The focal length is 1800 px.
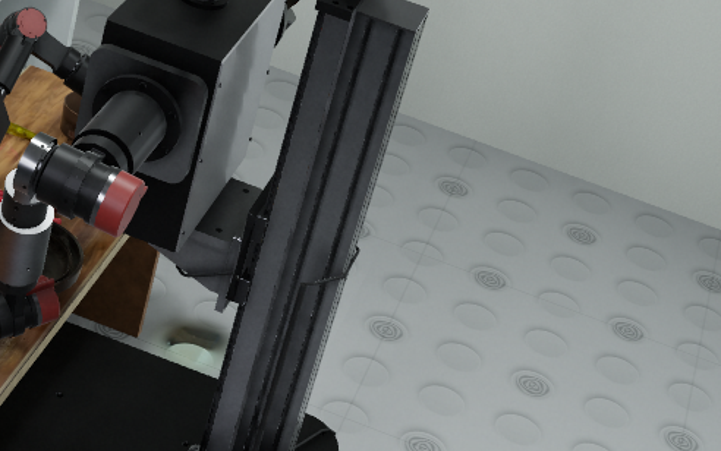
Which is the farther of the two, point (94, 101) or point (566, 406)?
point (566, 406)

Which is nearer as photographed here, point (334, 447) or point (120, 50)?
point (120, 50)

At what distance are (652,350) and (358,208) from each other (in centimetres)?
173.2

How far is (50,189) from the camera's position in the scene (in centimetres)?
207.7

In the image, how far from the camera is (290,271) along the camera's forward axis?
8.193ft

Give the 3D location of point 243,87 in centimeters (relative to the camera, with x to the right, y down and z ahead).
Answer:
(-15.8, -18.7, 243.6)

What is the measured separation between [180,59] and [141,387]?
0.856 metres

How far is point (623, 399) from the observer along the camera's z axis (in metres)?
3.817

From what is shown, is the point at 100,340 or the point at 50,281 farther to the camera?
the point at 100,340

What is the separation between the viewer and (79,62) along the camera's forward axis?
2769 millimetres

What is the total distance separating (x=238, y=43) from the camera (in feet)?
7.528

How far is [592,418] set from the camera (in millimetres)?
3734

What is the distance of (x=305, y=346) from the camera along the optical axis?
2.567 meters

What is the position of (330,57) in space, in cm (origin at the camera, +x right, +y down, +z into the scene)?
(-3.8, -21.3, 228.8)

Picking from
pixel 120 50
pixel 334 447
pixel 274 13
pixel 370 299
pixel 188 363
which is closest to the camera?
pixel 120 50

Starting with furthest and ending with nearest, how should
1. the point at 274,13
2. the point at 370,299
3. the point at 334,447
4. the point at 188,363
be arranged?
the point at 370,299 → the point at 188,363 → the point at 334,447 → the point at 274,13

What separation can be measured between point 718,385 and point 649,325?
0.221m

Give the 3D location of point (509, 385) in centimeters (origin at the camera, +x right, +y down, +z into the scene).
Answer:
(30.9, 33.4, 375.3)

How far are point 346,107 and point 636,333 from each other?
183.4 centimetres

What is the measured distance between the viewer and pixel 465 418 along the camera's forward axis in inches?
142.76

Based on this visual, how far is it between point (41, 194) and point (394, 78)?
0.495 meters

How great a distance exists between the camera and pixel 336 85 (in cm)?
233.9

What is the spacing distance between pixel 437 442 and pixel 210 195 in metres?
1.207
